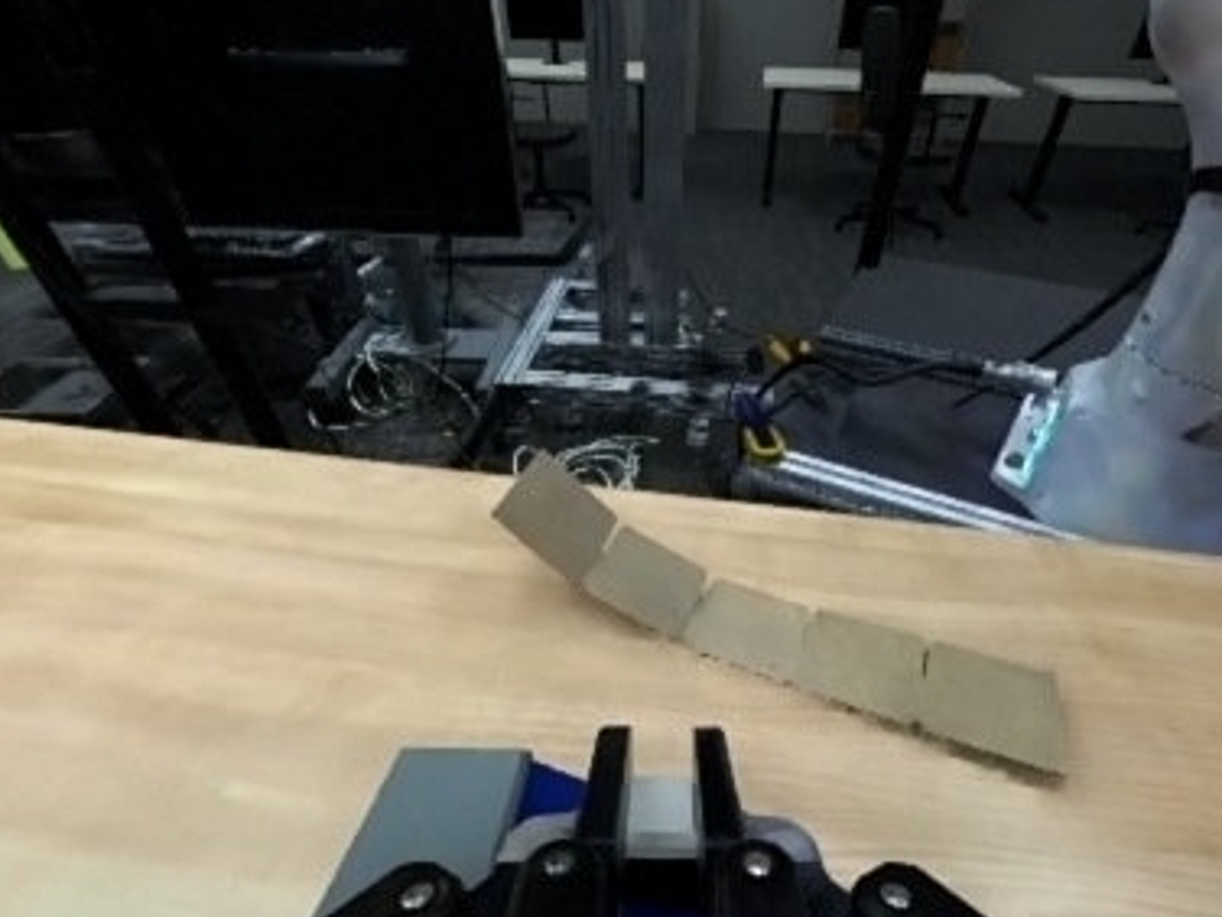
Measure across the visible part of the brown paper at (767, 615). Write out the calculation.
Actual size ~ 24.2 cm
Opposite edges: (500, 498), (1062, 745)
Size in the image = sqrt((1062 - 500)**2 + (745 - 498)**2) = 614 px
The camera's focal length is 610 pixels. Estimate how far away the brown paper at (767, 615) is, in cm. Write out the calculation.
Distance from the camera = focal length * actual size / size in the image = 610 * 24.2 / 614 = 24.0 cm
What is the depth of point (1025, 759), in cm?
22.4
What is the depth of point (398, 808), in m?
0.131
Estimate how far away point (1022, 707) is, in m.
0.239
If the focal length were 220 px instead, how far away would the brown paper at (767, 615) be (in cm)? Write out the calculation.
Distance from the camera = focal length * actual size / size in the image = 220 * 24.2 / 614 = 8.7 cm
